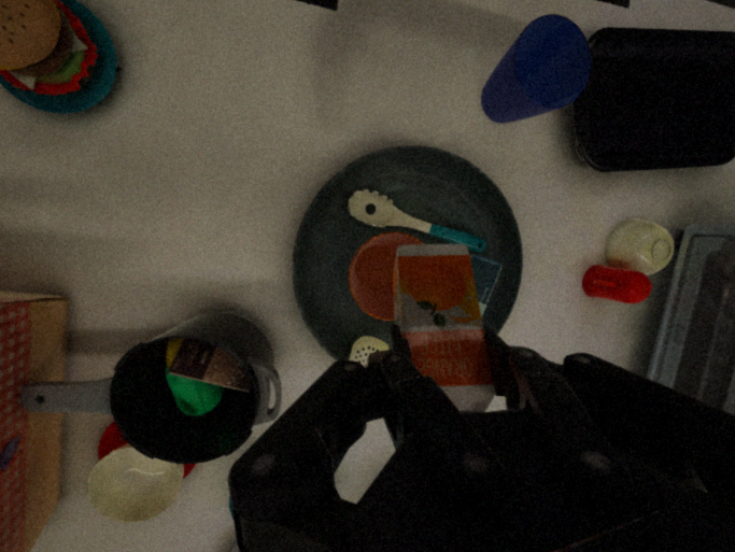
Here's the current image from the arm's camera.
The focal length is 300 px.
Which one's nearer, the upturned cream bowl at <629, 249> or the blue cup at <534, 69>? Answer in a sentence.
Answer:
Pretty sure it's the blue cup.
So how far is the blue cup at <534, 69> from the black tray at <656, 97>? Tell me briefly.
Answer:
Best guess: 19.6 cm.
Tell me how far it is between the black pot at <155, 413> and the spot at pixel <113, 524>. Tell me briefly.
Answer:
Roughly 17.9 cm.
